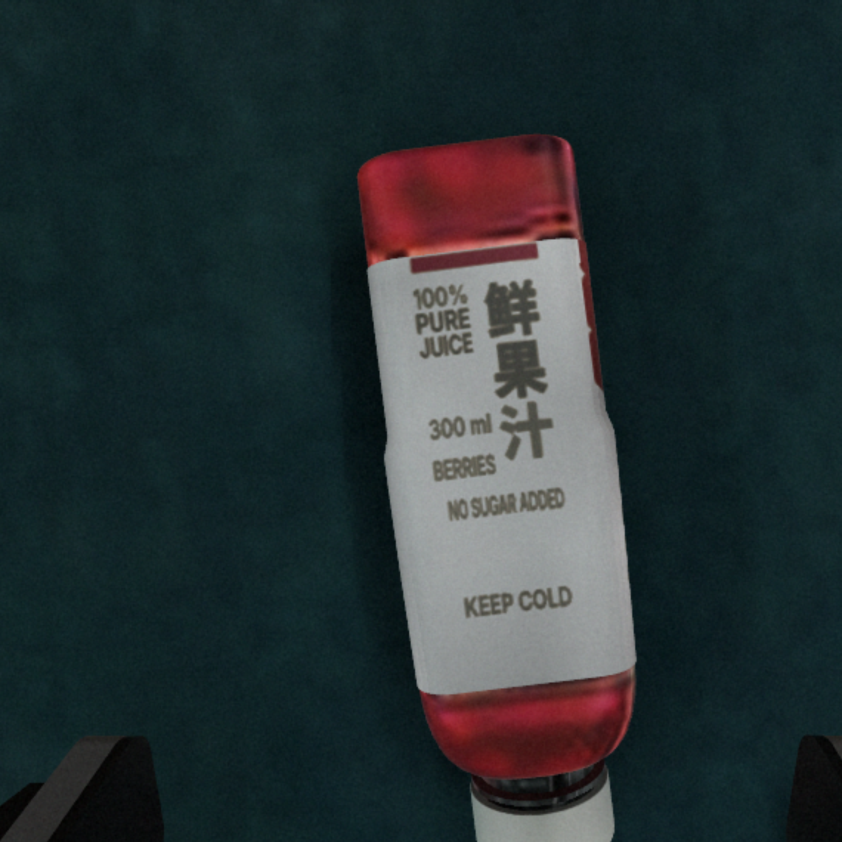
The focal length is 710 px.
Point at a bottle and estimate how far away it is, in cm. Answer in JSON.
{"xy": [538, 720], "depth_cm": 17.3}
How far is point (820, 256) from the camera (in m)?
0.23
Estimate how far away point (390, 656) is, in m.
0.23
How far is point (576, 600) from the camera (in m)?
0.17
